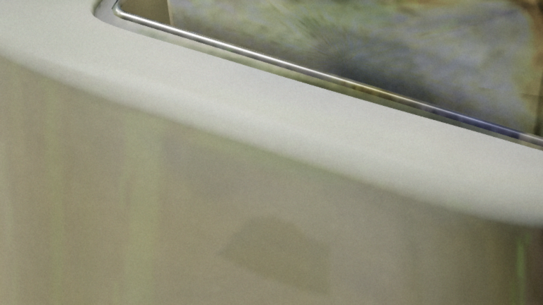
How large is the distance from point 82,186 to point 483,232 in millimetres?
128

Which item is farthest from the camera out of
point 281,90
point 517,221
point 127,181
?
point 127,181

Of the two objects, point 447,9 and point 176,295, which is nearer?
point 447,9

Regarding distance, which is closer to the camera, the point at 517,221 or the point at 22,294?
the point at 517,221

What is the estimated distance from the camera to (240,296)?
1.544 feet

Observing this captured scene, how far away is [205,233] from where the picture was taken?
0.463 m

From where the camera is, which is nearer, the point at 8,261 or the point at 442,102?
the point at 442,102

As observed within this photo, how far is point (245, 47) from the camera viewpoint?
461mm

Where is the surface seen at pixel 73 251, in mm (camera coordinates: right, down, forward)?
(-60, 30, 499)

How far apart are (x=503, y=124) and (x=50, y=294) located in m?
0.160

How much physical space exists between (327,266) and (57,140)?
0.089 metres

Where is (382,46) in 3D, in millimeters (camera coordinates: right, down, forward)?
(30, -29, 446)

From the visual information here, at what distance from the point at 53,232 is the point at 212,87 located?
0.284 ft

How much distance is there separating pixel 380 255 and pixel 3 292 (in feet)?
0.515

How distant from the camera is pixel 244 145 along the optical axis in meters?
0.435

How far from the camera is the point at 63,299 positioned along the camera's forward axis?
1.685ft

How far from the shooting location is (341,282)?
1.462 feet

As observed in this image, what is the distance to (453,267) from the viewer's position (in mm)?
421

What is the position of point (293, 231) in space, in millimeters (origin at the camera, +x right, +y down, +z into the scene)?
(6, 21, 444)

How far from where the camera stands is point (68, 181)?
1.581 feet

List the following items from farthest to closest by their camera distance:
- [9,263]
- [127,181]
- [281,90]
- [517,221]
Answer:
[9,263], [127,181], [281,90], [517,221]

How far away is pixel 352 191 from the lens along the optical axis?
424mm

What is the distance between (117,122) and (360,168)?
7.6cm
